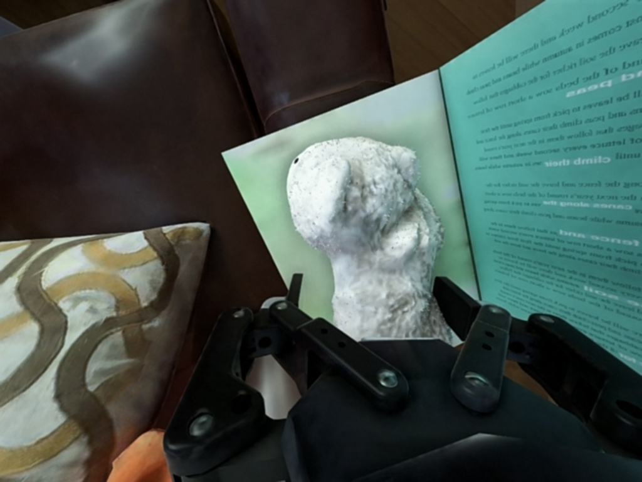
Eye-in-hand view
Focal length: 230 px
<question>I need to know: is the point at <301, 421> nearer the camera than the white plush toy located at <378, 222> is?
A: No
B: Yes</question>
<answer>B</answer>
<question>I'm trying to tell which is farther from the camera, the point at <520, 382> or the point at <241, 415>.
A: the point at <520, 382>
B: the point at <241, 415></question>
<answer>A</answer>
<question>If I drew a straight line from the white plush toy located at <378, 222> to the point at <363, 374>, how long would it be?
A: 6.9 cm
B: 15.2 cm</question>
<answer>A</answer>
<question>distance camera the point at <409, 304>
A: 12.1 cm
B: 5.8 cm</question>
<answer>A</answer>
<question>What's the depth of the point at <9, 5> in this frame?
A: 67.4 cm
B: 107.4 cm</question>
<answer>A</answer>
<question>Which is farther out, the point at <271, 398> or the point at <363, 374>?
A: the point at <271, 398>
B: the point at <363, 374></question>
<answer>A</answer>
